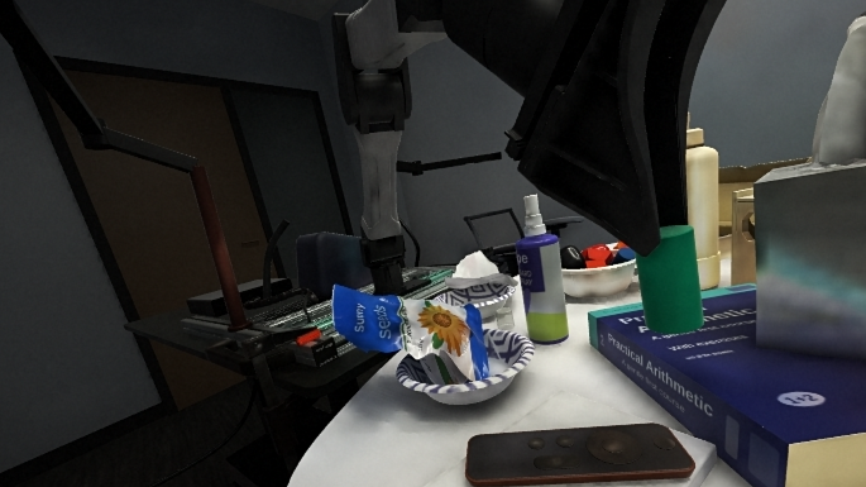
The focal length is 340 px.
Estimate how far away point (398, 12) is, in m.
0.29
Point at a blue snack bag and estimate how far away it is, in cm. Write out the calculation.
Pixel: (407, 328)
Endpoints: (333, 327), (486, 349)
Apparent size = sqrt((486 - 333)^2 + (349 - 327)^2) = 155 px
Physical size: about 16.3 cm
Depth = focal length * physical size / apparent size = 340 * 16.3 / 155 = 35.8 cm
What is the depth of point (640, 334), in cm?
32.5
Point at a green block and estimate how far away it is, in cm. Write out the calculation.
Pixel: (675, 254)
Endpoints: (662, 226), (674, 333)
Apparent size = sqrt((674 - 662)^2 + (333 - 226)^2) = 108 px
Physical size: about 6.0 cm
Depth = focal length * physical size / apparent size = 340 * 6.0 / 108 = 18.9 cm
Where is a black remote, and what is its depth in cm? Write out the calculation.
Pixel: (627, 448)
Endpoints: (466, 460), (685, 449)
Apparent size = sqrt((685 - 466)^2 + (460 - 449)^2) = 219 px
Physical size: about 13.8 cm
Depth = focal length * physical size / apparent size = 340 * 13.8 / 219 = 21.4 cm
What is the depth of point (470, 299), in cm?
66.9
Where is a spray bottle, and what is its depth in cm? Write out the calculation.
Pixel: (549, 273)
Endpoints: (535, 235), (551, 345)
Apparent size = sqrt((551 - 535)^2 + (345 - 235)^2) = 111 px
Physical size: about 13.9 cm
Depth = focal length * physical size / apparent size = 340 * 13.9 / 111 = 42.6 cm
